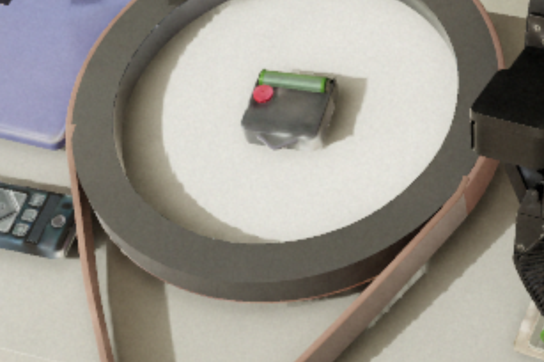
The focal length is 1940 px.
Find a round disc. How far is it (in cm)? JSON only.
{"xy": [144, 89], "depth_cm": 140.0}
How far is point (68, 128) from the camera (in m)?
1.357
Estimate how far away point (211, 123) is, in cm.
137.5
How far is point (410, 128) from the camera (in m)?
1.354
